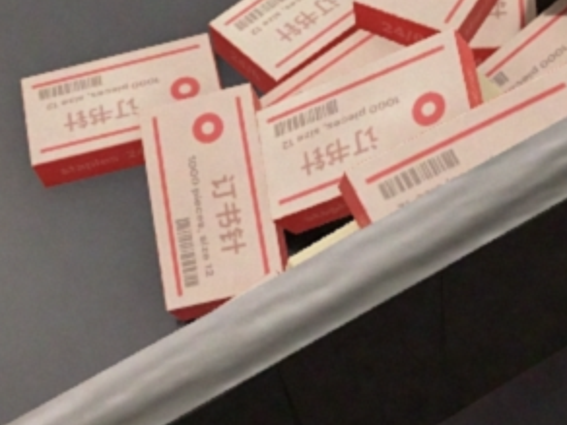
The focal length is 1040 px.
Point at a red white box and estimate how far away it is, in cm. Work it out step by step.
Pixel: (189, 167)
Edges: (153, 213), (267, 192)
Apparent size = √((267 - 153)² + (213 - 192)²) = 116 px
True size ≈ 3.7 cm
Depth = focal length × true size / apparent size = 1040 × 3.7 / 116 = 33.2 cm
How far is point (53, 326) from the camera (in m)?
0.34
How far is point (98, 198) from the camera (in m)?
0.36
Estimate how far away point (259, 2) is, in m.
0.37
